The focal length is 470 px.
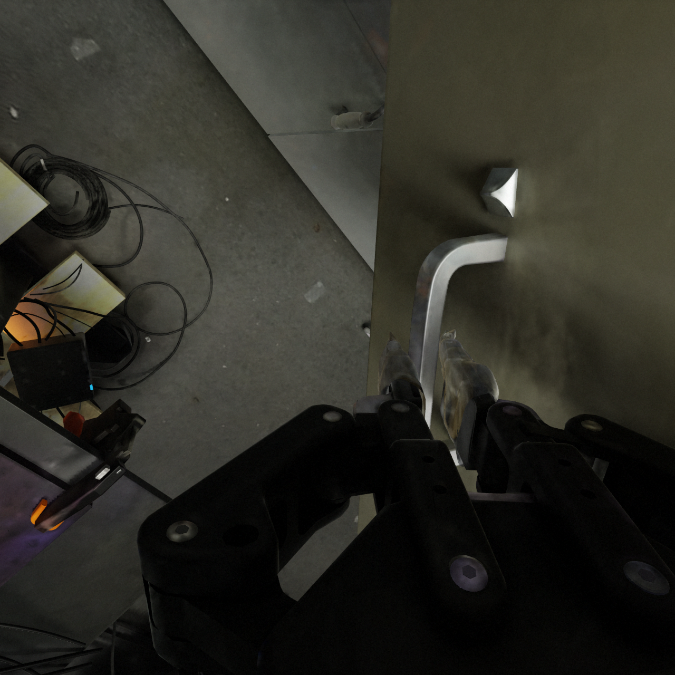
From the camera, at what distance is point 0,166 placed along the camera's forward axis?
2.935ft

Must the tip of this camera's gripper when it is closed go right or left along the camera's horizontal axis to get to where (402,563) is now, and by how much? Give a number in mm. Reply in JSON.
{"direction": "left", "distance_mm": 21}

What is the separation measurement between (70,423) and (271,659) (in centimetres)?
63.9

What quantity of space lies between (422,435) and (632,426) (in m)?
0.07

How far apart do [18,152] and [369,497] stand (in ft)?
3.61

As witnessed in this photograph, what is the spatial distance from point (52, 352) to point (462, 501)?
3.565ft

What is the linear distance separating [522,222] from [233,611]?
0.470ft

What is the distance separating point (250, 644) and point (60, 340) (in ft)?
3.56

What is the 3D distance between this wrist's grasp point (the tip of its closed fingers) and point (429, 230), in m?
0.06

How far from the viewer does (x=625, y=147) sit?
0.412 feet

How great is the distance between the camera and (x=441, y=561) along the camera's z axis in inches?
2.75

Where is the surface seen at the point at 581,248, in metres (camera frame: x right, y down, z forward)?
(0.073, -0.027, 0.141)

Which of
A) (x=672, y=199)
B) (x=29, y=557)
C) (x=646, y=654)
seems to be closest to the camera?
(x=646, y=654)

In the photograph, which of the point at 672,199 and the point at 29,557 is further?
the point at 29,557

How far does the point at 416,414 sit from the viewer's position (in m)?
0.12

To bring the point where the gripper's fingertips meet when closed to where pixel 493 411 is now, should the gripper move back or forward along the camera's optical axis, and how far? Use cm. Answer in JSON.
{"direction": "back", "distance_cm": 6.0}

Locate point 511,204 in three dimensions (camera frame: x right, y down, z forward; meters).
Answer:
(0.059, -0.045, 0.162)

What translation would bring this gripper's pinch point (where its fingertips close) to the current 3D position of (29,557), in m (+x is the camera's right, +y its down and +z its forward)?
(-0.345, 0.218, 0.297)

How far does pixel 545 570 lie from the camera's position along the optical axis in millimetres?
77

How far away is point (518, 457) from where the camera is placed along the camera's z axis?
0.336 ft

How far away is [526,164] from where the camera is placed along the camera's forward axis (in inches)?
6.17

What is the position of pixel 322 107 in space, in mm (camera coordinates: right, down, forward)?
(-22, -350, 721)

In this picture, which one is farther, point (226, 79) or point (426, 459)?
point (226, 79)

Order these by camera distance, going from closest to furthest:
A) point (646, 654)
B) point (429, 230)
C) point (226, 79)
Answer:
point (646, 654) < point (429, 230) < point (226, 79)

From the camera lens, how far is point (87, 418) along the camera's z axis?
110.9cm

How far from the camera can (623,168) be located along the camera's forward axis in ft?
0.42

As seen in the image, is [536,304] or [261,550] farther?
[536,304]
